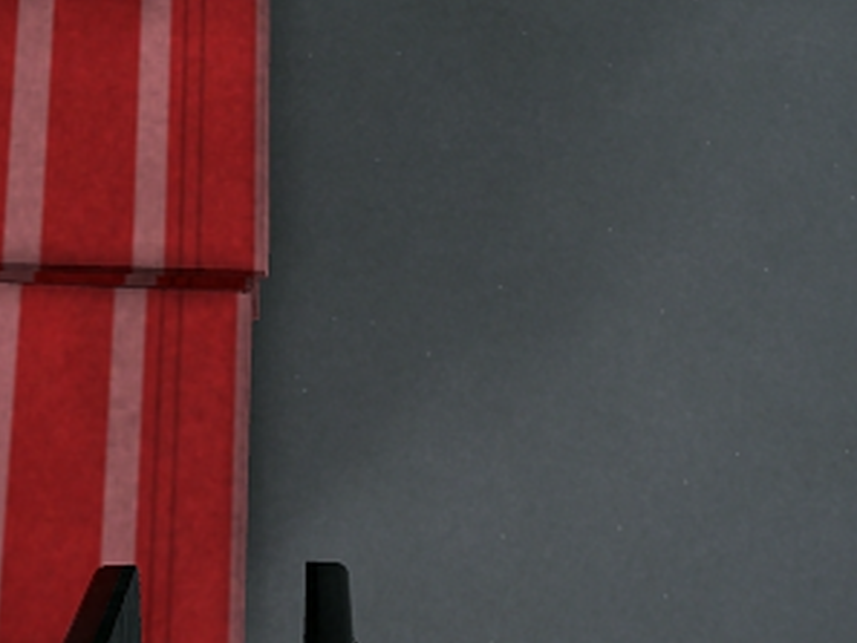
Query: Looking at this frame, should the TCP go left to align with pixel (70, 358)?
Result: yes
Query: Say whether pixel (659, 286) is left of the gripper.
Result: no
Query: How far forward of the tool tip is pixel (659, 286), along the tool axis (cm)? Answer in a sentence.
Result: The forward offset of pixel (659, 286) from the gripper's fingertips along the tool axis is 9.8 centimeters.
